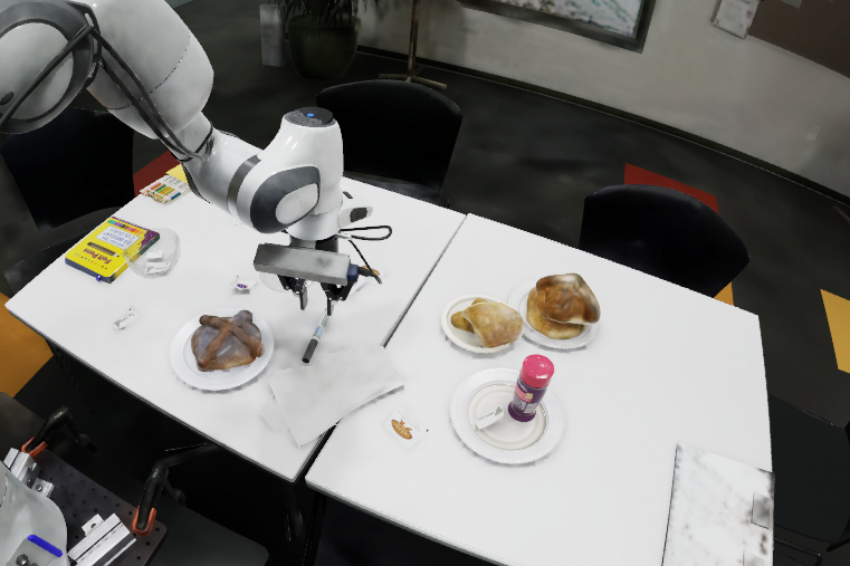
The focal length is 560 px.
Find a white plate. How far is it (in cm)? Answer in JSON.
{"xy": [536, 434], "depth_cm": 86.6}
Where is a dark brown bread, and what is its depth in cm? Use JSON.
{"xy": [237, 345], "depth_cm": 90.5}
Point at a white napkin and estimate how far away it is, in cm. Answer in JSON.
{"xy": [304, 416], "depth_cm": 84.8}
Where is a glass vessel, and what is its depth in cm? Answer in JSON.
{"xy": [152, 271], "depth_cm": 100.5}
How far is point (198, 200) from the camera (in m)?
1.25
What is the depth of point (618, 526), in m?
0.75
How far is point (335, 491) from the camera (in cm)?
76.5
